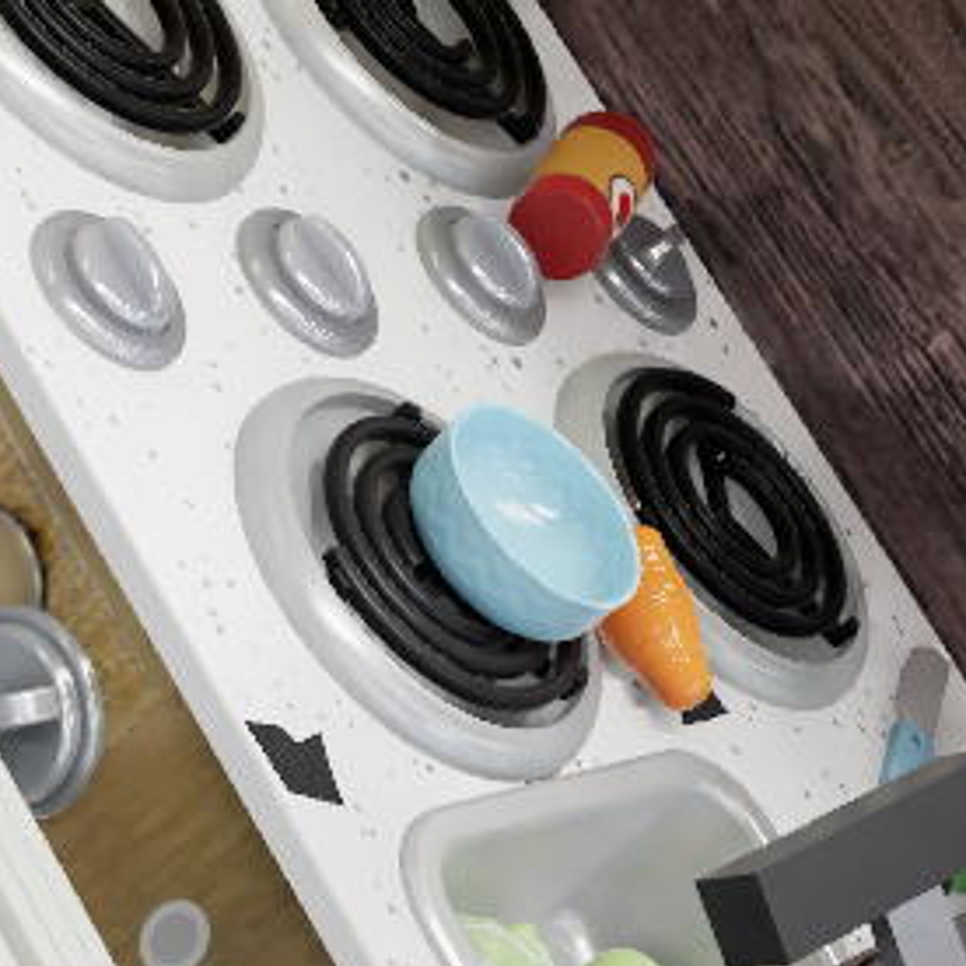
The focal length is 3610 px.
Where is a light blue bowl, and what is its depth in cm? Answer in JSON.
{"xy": [477, 505], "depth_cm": 106.6}
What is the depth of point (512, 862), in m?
1.05
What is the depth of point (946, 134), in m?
1.24
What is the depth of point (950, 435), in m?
1.25
